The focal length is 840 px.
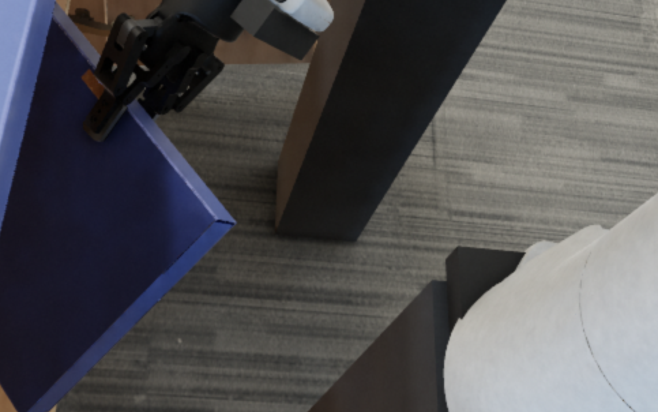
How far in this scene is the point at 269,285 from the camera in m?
1.372

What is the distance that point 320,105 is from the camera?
106.2cm

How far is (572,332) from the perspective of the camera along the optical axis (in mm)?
384

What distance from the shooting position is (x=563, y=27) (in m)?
1.736

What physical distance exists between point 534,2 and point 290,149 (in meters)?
0.740

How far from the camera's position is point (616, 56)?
1733mm

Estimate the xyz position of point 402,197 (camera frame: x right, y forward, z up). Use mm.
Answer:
(131, 1492, 16)

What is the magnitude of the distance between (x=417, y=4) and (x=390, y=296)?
661mm

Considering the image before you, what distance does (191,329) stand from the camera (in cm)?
131.6

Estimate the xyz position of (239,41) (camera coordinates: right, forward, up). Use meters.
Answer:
(-0.152, 1.404, 0.278)

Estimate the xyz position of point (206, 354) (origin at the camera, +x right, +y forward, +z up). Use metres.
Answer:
(-0.191, 1.305, -0.230)

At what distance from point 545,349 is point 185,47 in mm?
379

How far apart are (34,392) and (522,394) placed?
419mm

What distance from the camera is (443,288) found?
0.545 meters

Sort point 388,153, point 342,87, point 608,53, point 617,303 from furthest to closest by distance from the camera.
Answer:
point 608,53 > point 388,153 > point 342,87 > point 617,303

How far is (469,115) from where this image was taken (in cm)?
159.5

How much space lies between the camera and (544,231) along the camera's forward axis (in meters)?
1.523

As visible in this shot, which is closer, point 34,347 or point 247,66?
point 34,347

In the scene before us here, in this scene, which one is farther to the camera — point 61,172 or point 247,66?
point 247,66

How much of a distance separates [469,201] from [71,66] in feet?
3.143

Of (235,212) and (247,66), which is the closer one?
(235,212)

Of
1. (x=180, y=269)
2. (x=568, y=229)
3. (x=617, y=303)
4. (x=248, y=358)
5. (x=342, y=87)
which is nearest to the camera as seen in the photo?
(x=617, y=303)

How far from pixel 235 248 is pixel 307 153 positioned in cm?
30.6
